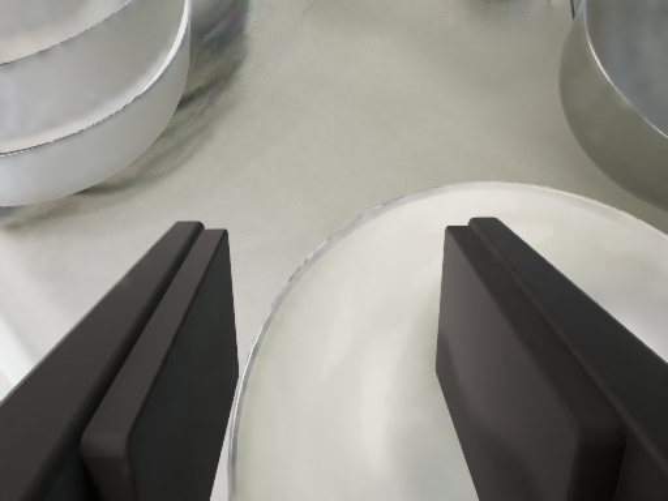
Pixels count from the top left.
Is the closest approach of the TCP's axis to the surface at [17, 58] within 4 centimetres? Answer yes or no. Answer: No
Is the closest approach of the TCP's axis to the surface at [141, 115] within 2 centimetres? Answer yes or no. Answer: No
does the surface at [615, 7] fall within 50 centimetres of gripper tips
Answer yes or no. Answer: Yes
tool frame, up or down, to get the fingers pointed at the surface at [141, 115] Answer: Go up.
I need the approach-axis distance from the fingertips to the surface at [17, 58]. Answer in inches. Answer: Roughly 2.5 inches ahead of the tips.
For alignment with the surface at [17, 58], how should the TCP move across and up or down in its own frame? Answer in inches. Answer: The alignment correction needed for the surface at [17, 58] in the gripper's own frame is 2.7 inches to the left and 1.1 inches up.
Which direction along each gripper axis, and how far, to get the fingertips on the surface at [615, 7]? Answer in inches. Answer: You'd move 4.7 inches to the right, 1.7 inches up and 7.1 inches forward.
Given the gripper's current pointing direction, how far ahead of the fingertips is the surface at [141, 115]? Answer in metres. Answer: It's 0.096 metres.
